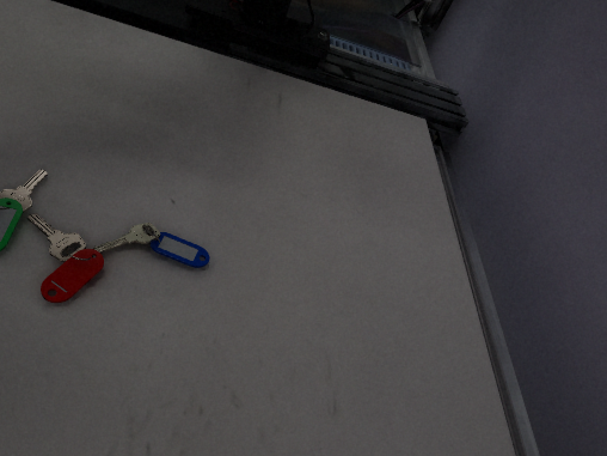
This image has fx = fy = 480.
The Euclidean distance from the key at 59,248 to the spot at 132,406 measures 0.130 metres.
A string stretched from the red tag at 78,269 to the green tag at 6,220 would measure 0.067 metres.
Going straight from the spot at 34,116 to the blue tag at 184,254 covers 0.200 metres.
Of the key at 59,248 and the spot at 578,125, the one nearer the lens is the key at 59,248.
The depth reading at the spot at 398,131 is 0.627 metres.
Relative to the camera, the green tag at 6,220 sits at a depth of 0.344 metres.
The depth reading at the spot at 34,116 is 0.429 metres.
